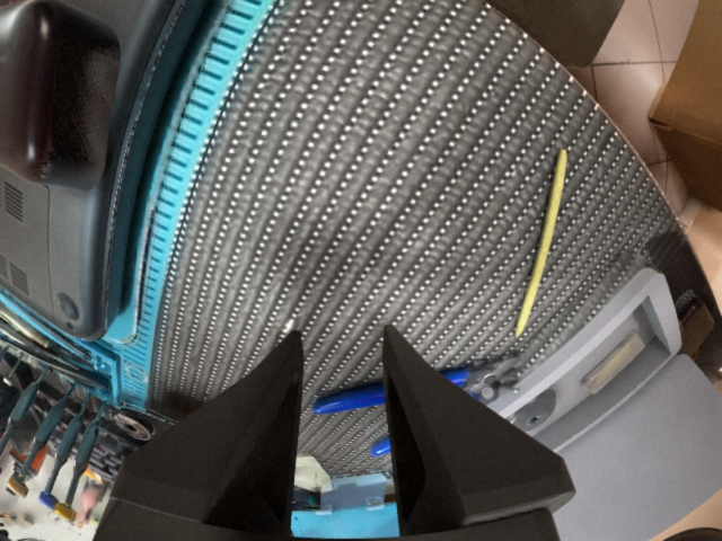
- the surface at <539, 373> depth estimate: 0.159 m
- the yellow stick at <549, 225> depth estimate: 0.134 m
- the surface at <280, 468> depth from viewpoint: 0.083 m
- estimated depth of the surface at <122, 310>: 0.155 m
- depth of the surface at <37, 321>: 0.148 m
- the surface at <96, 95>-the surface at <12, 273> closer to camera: the surface at <96, 95>
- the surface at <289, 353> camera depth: 0.090 m
